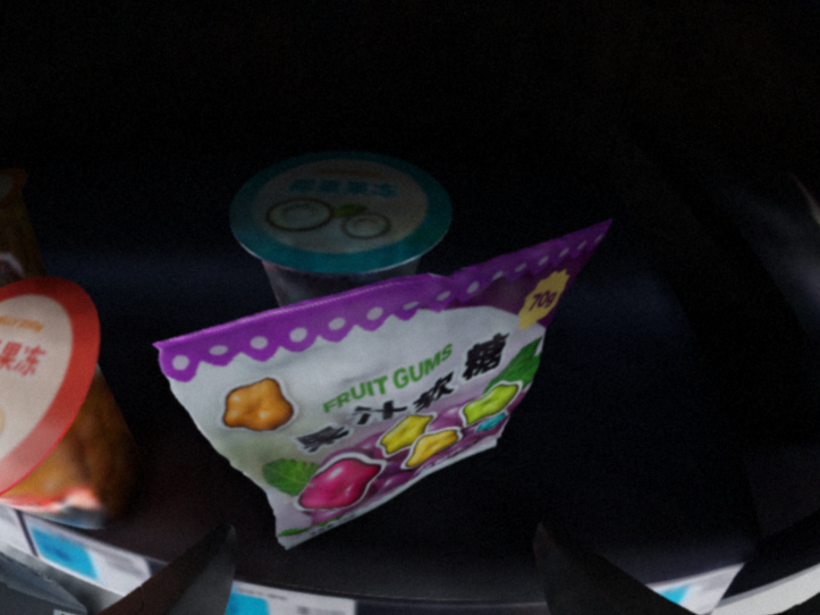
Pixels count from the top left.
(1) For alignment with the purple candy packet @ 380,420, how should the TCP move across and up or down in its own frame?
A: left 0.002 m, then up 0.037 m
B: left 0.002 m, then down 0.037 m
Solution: A
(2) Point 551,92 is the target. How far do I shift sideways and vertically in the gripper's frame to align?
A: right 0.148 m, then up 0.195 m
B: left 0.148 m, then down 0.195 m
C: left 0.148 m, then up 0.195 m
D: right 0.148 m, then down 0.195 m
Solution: A
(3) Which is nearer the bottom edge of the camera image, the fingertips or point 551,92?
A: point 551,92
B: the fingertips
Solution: B
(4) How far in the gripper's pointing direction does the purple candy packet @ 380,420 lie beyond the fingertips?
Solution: 0.007 m
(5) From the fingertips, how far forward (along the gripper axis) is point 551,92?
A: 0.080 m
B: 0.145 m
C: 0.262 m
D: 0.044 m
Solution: C
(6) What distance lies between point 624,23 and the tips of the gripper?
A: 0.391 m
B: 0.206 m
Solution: A
